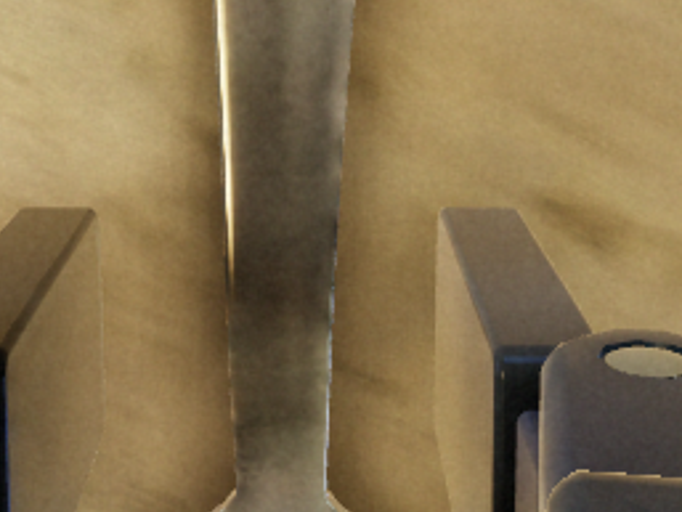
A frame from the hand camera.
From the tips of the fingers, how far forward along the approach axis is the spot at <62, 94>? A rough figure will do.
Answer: 0.01m
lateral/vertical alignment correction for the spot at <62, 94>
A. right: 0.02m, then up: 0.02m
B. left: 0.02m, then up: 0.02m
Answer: B
